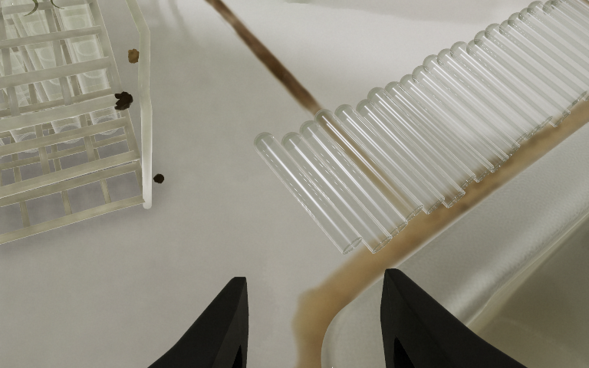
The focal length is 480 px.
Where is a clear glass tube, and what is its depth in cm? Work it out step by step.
Pixel: (270, 153)
Edges: (256, 135), (354, 248)
Apparent size = √((354 - 256)² + (248 - 135)²) = 150 px
Real size ≈ 7.1 cm
Depth = focal length × real size / apparent size = 480 × 7.1 / 150 = 22.7 cm
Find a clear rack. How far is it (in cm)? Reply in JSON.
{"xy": [77, 108], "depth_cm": 15.1}
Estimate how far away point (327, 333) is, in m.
0.195
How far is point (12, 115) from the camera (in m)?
0.149
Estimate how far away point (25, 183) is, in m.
0.170
